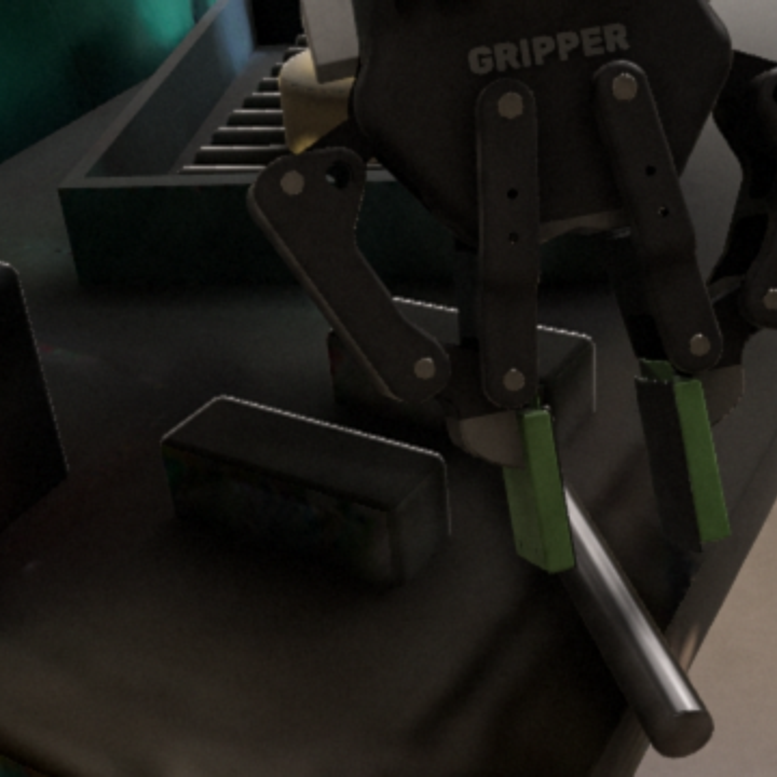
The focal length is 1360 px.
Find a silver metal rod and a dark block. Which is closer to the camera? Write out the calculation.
Silver metal rod: at (598, 596), depth ≈ 31.5 cm
Dark block: at (214, 482), depth ≈ 36.3 cm
Compare the depths: 31.5 < 36.3
Closer to the camera: silver metal rod
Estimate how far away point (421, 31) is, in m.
0.285
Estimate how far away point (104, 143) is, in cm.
52.2
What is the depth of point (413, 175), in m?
0.290
